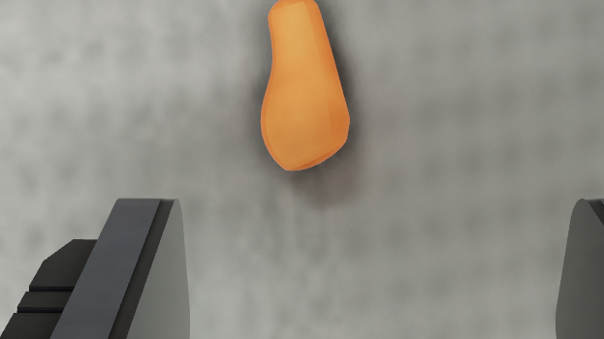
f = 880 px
1. Does aligning the hand with the spot at [8, 275] involve moving right? (yes/no)
no
2. If the gripper moves 4 cm in the direction it points, is it still short of the spot at [310, 60], or not? (yes/no)
yes
3. To line the hand up with the spot at [310, 60], how far left or right, and how far up or down?
0.8 cm to the left and 0.9 cm up, roughly.
4. does the gripper need to shift left to line up with the spot at [499, 142]
(yes/no)
no
